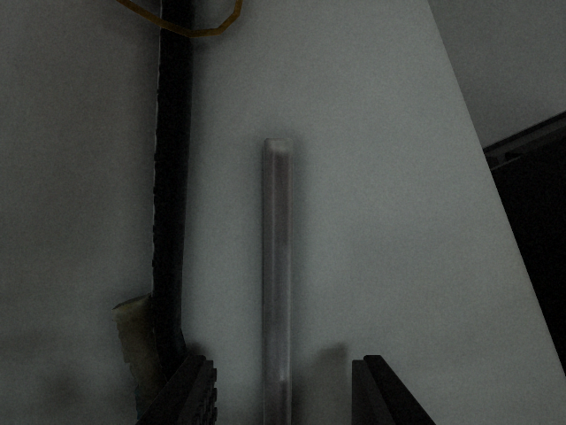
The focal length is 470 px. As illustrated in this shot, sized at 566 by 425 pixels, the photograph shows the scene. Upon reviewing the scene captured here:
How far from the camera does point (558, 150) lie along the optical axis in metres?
0.507

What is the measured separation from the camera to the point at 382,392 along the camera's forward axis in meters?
0.096

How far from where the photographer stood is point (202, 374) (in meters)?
0.106

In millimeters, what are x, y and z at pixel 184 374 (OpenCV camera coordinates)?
(-22, 36, 104)

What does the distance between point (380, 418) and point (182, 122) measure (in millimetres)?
88

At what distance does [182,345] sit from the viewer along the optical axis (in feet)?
0.464

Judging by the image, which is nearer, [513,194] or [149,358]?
[149,358]

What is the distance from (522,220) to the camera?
1.698 feet

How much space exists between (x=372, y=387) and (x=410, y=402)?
0.011 metres

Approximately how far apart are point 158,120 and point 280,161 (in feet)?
0.114

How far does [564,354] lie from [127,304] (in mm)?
561

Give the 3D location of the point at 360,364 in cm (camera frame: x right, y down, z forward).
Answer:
(1.8, 3.6, 11.3)

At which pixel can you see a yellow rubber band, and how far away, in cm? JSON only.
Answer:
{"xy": [236, 14], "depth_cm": 12.8}

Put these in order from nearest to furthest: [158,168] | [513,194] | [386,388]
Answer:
[386,388] → [158,168] → [513,194]

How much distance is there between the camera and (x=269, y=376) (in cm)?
13.8

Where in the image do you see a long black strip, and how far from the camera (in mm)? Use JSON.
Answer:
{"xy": [170, 184], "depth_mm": 130}

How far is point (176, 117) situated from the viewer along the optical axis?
12.8cm

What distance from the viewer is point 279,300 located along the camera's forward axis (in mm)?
134

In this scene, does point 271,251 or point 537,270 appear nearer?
point 271,251

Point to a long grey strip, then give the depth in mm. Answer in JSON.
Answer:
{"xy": [274, 208], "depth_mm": 131}
